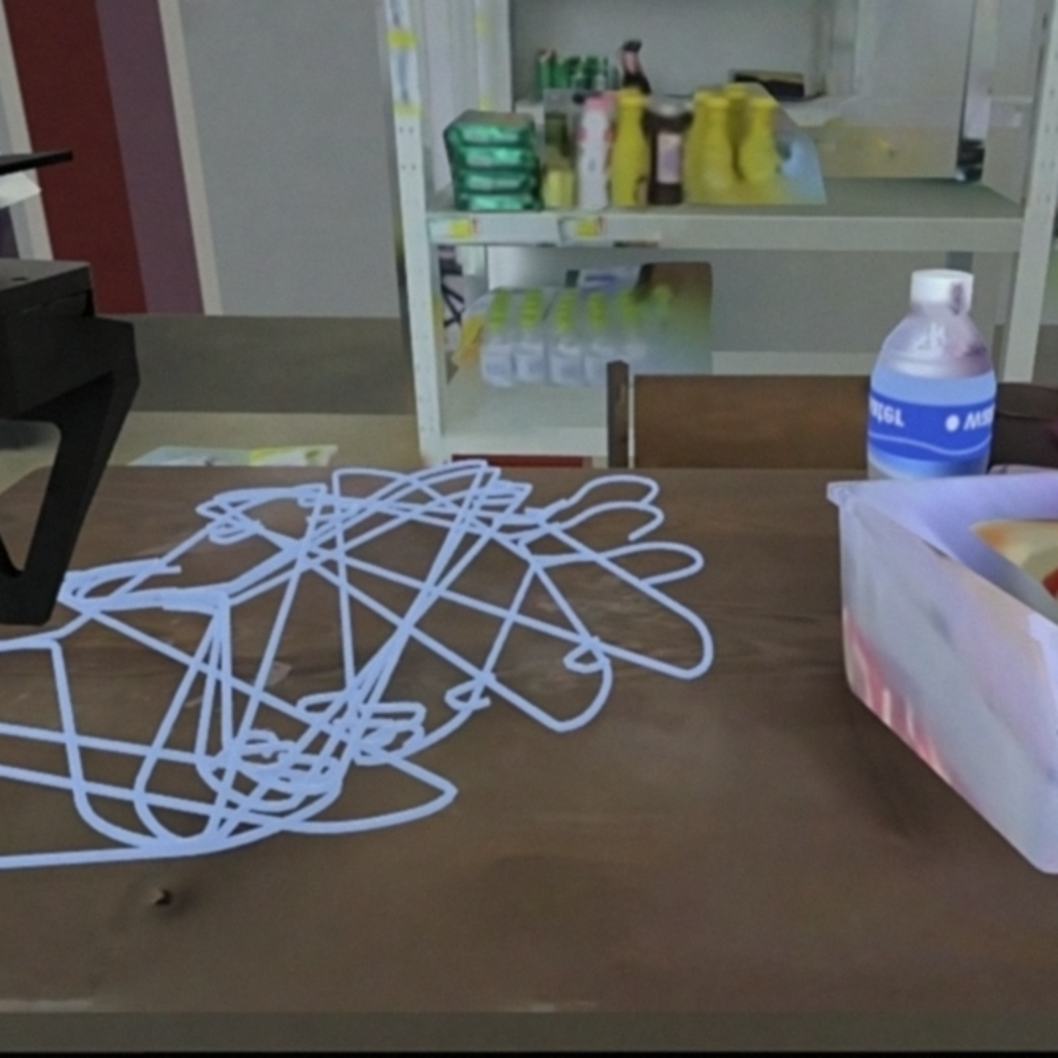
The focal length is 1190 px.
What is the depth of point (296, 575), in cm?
73.1
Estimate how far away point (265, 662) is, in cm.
62.7
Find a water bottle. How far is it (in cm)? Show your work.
Location: (940, 418)
Opposite edges: (869, 395), (994, 402)
Span in pixels = √((994 - 869)² + (402 - 395)²) = 125 px
True span ≈ 6.7 cm
Depth = focal length · true span / span in pixels = 1190 · 6.7 / 125 = 63.8 cm
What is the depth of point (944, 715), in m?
0.57
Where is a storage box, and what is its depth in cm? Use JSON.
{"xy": [1031, 634], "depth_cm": 48.5}
